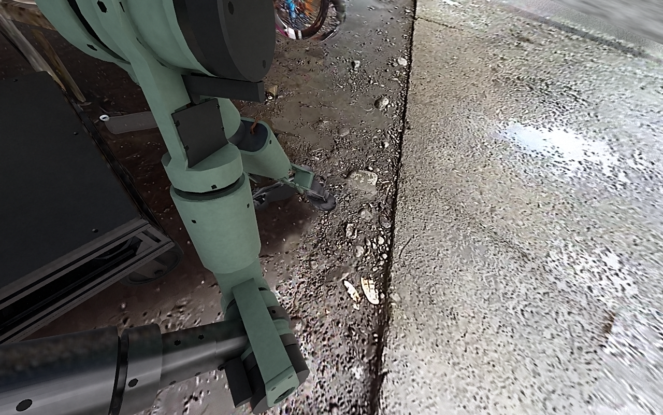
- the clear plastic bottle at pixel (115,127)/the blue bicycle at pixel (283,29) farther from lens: the blue bicycle
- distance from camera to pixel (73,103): 59.5 cm
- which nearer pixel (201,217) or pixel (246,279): pixel (201,217)
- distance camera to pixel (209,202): 17.4 cm
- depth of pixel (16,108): 47.4 cm
